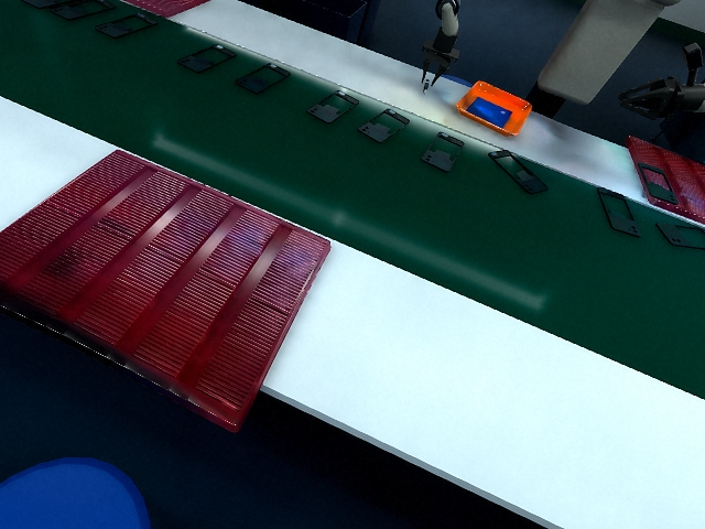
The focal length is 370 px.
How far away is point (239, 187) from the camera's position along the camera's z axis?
711 millimetres

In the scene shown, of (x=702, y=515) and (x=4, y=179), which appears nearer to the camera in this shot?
(x=702, y=515)

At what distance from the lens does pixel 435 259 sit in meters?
0.723

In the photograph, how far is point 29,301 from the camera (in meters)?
0.459

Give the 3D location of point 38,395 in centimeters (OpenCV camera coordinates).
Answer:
(-93.9, 39.0, 103.1)

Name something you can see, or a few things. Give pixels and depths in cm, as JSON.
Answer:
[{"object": "orange tray", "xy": [503, 97], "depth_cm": 122.9}, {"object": "green conveyor belt", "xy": [427, 233], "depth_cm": 76.4}]

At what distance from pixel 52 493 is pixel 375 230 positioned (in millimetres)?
721

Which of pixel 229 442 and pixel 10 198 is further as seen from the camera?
pixel 229 442

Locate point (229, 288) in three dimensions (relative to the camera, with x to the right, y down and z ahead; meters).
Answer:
(-0.189, 0.036, 0.553)

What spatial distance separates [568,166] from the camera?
3.482 feet

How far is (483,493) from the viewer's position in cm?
49.3

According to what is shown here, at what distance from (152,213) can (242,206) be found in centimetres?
15.0

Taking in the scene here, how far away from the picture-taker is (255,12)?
121.8 cm

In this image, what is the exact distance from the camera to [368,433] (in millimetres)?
489

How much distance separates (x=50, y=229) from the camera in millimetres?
529

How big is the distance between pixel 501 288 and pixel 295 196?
17.10 inches

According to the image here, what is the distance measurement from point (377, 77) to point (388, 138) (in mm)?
313

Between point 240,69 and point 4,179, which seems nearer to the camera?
point 4,179
